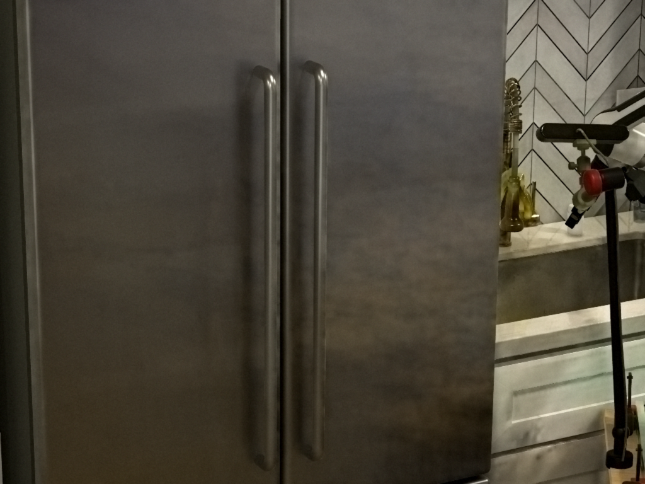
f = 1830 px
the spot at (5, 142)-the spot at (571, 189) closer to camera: spot at (5, 142)
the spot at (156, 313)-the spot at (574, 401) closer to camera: spot at (156, 313)
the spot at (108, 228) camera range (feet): 9.8
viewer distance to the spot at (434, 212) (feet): 10.8
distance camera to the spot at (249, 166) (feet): 10.1
